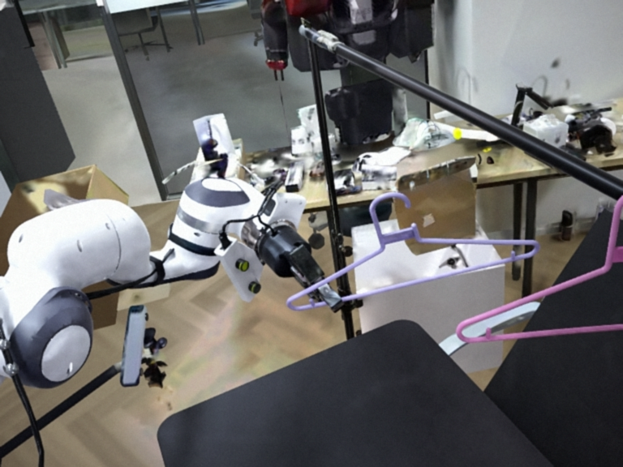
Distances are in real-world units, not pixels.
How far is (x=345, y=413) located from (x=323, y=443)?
3.56 inches

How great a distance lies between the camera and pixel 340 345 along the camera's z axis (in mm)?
1582

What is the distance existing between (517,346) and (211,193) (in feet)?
3.471

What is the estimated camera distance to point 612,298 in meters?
1.453

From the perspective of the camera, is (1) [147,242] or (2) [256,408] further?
(2) [256,408]

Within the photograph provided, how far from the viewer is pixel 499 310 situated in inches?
28.58

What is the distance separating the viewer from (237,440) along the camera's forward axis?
1375 mm

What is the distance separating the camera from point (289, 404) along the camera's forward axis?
1.441 m

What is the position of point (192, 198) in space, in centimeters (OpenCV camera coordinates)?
(-19.7, -5.9, 101.7)

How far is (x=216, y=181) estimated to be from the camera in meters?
1.061

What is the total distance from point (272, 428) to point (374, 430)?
23.0cm

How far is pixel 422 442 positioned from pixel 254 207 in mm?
638

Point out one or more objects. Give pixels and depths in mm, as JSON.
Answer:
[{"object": "pink coat hanger", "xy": [617, 253], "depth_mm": 678}, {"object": "clothes rack", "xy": [585, 169], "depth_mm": 693}, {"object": "light purple coat hanger", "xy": [408, 234], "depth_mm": 849}]

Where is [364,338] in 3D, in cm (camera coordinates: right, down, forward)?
(13.8, 27.3, 159.2)

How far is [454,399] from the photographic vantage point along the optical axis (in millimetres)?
1386

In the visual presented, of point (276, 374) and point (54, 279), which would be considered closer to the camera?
point (54, 279)

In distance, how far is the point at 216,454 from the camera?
135.2cm

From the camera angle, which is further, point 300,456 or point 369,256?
point 300,456
